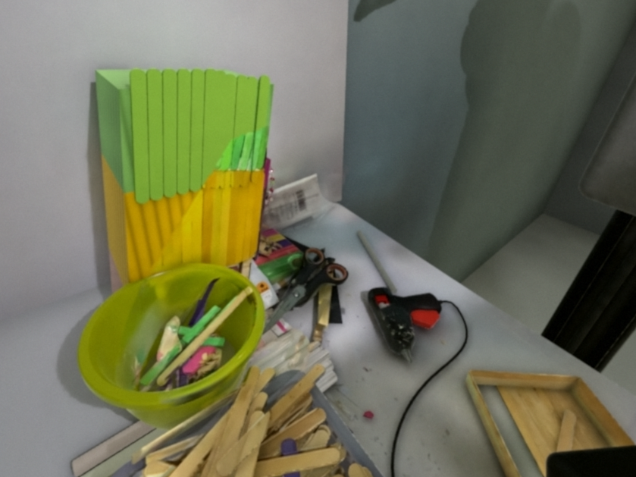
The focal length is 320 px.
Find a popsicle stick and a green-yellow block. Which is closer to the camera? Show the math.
Popsicle stick: pixel (249, 440), depth ≈ 18.7 cm
Green-yellow block: pixel (170, 205), depth ≈ 26.6 cm
Comparison: 18.7 < 26.6
Answer: popsicle stick
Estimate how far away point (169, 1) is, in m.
0.32
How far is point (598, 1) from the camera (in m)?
1.18
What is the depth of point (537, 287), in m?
1.56
